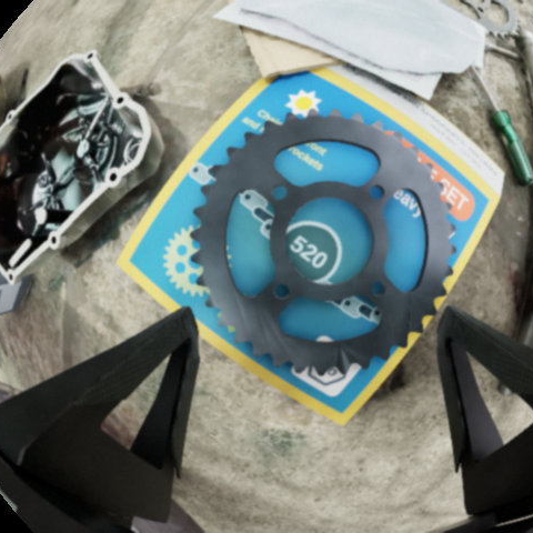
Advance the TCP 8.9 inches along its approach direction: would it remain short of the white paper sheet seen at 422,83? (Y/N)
N
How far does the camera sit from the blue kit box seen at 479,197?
about 6.9 inches
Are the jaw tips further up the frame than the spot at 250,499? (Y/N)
Y
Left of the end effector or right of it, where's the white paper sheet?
right
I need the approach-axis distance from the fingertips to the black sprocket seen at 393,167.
about 4.4 inches
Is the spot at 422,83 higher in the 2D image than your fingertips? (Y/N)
Y
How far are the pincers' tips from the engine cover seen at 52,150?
about 14.4 inches
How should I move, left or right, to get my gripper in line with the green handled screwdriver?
right
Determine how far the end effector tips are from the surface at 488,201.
about 7.2 inches
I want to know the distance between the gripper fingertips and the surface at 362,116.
about 6.2 inches
